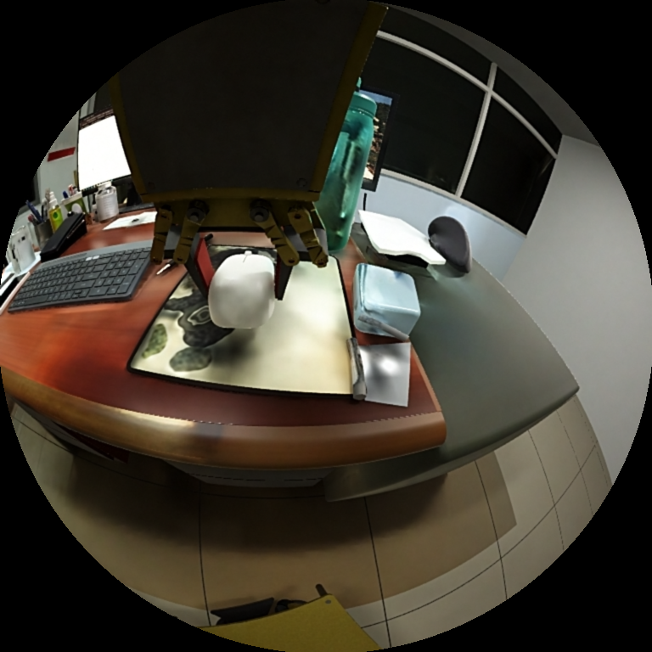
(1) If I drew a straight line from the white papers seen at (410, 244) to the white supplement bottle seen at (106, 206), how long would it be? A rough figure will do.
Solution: 81 cm
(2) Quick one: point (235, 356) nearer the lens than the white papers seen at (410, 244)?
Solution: Yes
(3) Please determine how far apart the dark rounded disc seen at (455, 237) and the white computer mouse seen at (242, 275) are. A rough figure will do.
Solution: 62 cm
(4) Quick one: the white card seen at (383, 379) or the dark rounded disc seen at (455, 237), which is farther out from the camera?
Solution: The dark rounded disc
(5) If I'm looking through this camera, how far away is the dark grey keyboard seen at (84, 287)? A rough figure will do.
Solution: 18 cm
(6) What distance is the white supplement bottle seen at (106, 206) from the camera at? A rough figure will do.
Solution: 34 cm
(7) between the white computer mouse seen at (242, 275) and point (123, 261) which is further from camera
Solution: Point (123, 261)
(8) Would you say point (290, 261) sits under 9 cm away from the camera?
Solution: No
